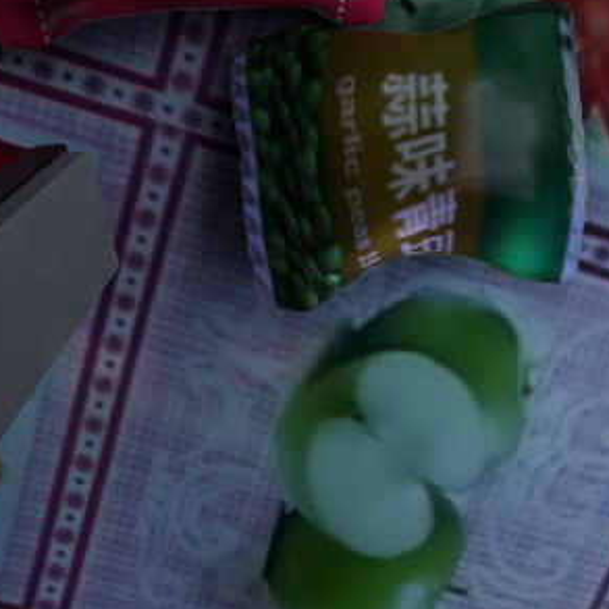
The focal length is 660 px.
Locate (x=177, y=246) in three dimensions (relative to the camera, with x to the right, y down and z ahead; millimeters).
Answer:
(-25, -13, 137)

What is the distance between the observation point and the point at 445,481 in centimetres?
14.8

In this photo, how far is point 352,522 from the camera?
15.5cm

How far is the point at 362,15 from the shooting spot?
0.11 meters

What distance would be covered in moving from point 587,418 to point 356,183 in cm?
7.7

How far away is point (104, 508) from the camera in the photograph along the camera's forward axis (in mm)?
161

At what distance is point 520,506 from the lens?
0.15 meters

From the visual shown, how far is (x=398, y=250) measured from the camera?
0.11 metres

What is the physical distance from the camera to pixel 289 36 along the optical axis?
0.11m

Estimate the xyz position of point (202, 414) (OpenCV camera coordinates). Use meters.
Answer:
(-0.020, 0.022, 0.148)

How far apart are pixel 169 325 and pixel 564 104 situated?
0.295ft

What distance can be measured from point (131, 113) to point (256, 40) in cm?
2.9

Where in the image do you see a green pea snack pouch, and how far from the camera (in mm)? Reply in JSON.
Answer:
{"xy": [360, 113], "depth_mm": 105}

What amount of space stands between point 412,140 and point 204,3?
41 mm

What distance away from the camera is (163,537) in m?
0.16
